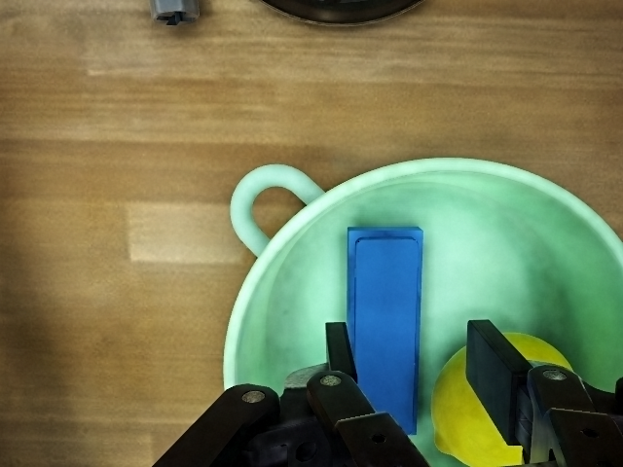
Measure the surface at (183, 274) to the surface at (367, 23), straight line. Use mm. 135 mm
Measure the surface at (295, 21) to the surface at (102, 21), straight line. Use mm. 80 mm
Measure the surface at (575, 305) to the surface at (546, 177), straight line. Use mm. 57 mm
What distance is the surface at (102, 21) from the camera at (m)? 0.209 m
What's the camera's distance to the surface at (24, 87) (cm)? 21.4 cm
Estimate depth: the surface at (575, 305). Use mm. 212 mm
